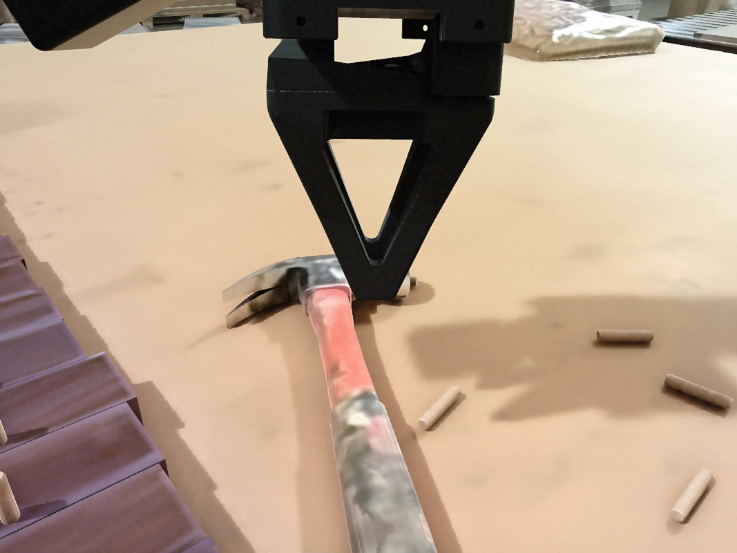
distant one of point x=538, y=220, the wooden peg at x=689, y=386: point x=538, y=220
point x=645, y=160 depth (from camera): 0.604 m
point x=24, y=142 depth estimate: 0.616 m
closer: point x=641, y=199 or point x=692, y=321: point x=692, y=321
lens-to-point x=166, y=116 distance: 0.705 m
